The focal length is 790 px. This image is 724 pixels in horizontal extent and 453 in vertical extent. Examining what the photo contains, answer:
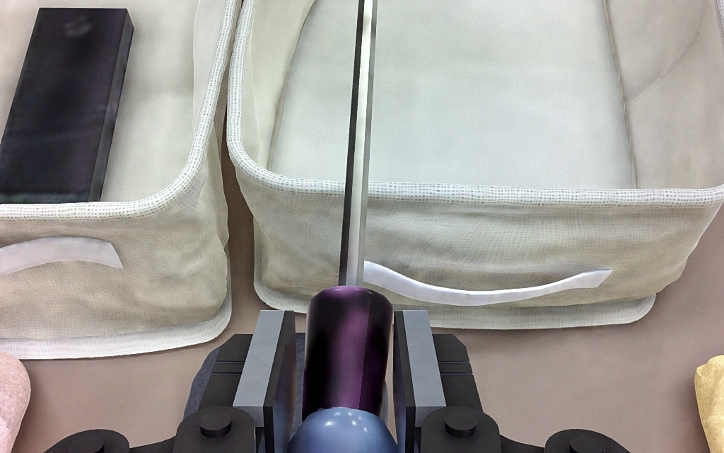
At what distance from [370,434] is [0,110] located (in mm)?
439

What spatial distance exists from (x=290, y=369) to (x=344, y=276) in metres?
0.03

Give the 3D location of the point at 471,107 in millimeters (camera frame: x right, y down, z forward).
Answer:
(69, -75, 500)

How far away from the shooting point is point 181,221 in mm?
337

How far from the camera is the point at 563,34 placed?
1.742 feet

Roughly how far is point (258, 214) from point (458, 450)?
0.25m

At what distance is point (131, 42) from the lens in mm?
530

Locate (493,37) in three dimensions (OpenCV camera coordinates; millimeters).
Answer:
(88, -126, 530)

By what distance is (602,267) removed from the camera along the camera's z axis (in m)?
0.36

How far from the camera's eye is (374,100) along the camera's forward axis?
1.657ft

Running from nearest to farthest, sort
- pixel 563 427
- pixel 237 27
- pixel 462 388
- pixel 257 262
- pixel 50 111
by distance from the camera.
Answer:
pixel 462 388, pixel 237 27, pixel 563 427, pixel 257 262, pixel 50 111

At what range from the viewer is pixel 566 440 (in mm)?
120

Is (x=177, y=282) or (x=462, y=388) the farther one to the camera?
(x=177, y=282)

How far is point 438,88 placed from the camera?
0.51 meters

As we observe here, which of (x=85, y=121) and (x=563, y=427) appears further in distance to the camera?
(x=85, y=121)

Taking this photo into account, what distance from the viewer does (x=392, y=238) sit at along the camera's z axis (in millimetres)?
341

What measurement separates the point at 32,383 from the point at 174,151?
15.7 cm
